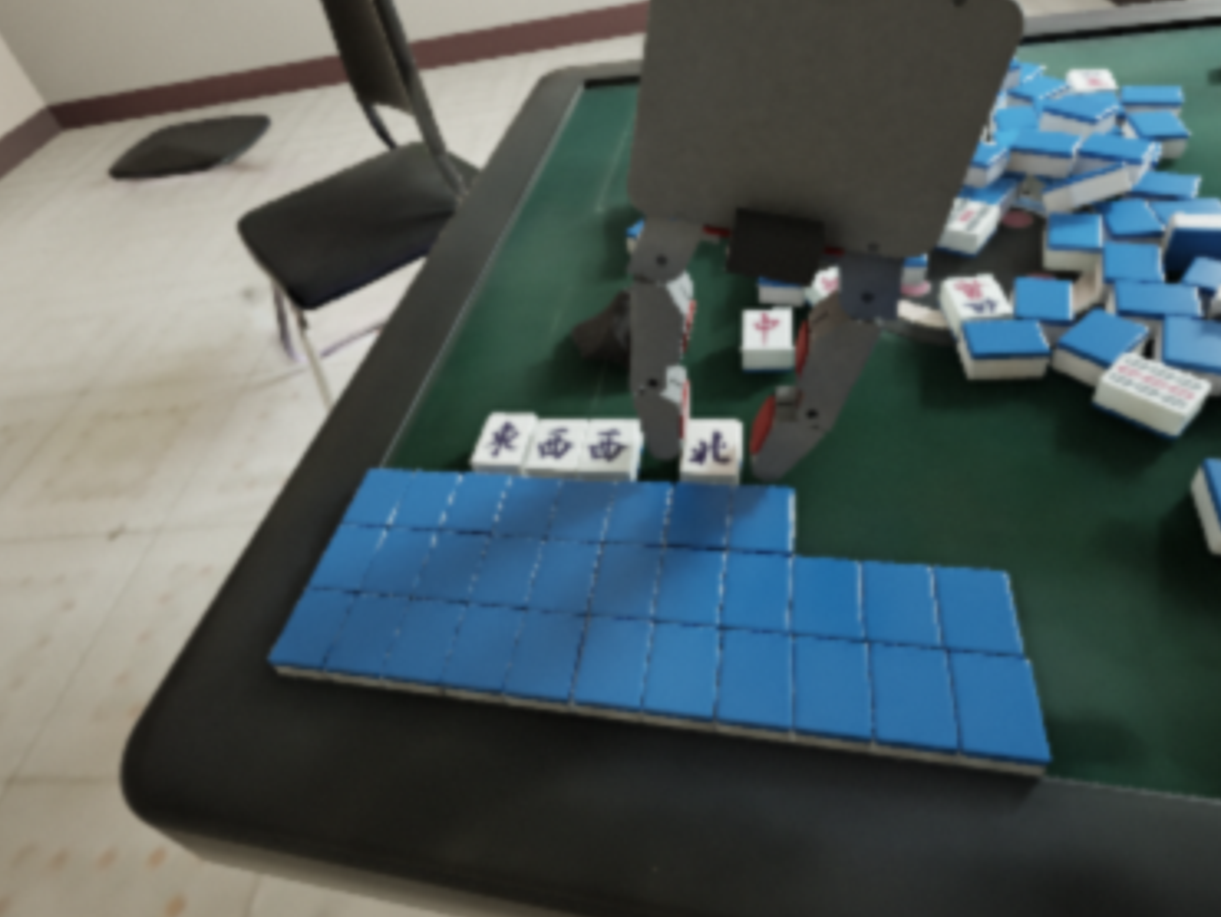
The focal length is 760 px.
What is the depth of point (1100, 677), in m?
0.353
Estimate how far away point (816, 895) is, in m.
0.304
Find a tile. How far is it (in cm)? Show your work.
Position in the image: (608, 681)
Edges: (606, 715), (617, 620)
Size in pixels = √((617 - 606)² + (715 - 620)²) = 96 px
Real size ≈ 4.6 cm
Depth = focal length · real size / size in pixels = 760 · 4.6 / 96 = 36.4 cm
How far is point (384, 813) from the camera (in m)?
0.358
